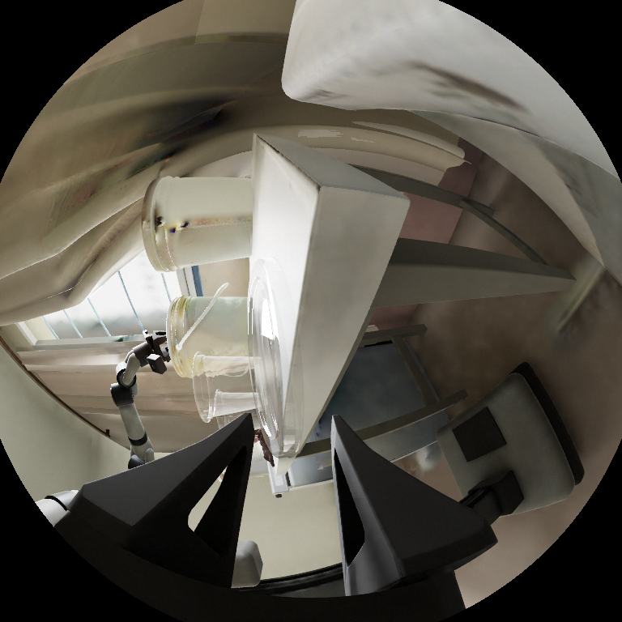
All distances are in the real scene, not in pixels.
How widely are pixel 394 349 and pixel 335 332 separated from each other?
3.811 feet

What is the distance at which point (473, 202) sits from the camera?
572 mm

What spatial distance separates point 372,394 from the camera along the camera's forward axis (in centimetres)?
95.6

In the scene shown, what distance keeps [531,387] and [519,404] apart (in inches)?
3.50

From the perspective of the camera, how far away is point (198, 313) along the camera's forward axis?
0.444m

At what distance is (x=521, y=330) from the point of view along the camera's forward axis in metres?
0.571

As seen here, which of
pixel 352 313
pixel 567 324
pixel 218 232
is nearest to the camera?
pixel 352 313

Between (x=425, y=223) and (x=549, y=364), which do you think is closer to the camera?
(x=549, y=364)

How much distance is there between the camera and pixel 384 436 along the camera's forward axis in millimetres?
812

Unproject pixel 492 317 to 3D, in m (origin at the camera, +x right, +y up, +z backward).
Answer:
(0.697, -0.026, -0.702)

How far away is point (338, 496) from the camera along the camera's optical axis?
2.57 inches

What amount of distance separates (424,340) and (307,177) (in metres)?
1.210

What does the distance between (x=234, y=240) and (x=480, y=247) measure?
0.881m

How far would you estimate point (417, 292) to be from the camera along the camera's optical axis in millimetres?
163

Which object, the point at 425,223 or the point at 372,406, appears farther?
the point at 372,406

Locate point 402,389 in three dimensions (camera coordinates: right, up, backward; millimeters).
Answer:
(427, -370, -987)

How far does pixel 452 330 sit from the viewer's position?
0.913 m
